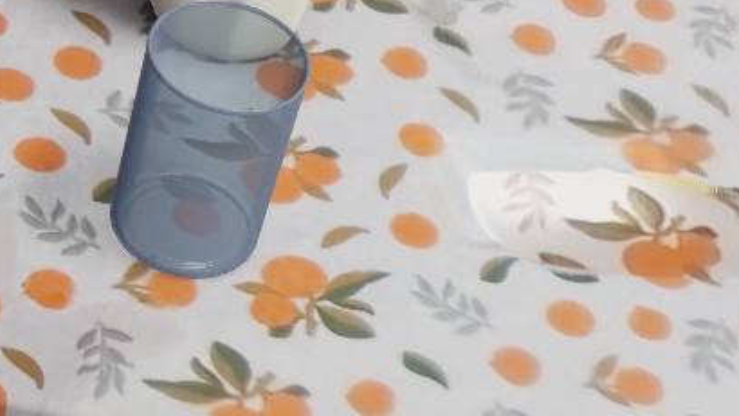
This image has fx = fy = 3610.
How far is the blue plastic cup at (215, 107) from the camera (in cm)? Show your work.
Actual size ≈ 11.4 cm
Endpoints: (174, 275), (242, 3)
Size in the image = sqrt((242 - 174)^2 + (275 - 3)^2) = 280 px
Distance from the camera = focal length * actual size / size in the image = 3610 * 11.4 / 280 = 147.0 cm
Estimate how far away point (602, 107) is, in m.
1.621
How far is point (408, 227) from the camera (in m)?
1.534
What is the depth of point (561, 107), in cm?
161.5
